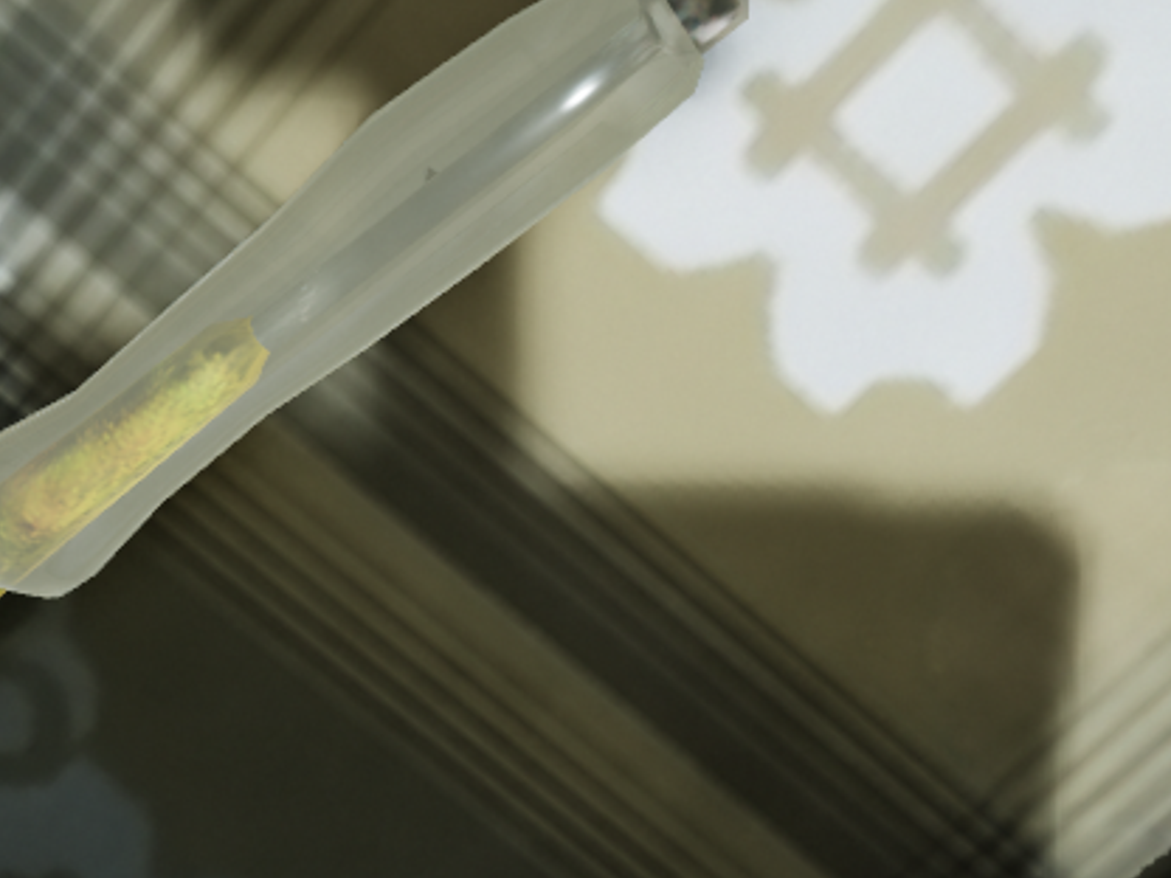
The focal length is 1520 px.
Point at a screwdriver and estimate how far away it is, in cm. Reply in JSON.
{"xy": [418, 215], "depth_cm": 12.0}
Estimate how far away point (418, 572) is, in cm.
14.4
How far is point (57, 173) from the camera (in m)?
0.134
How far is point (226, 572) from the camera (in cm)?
14.5
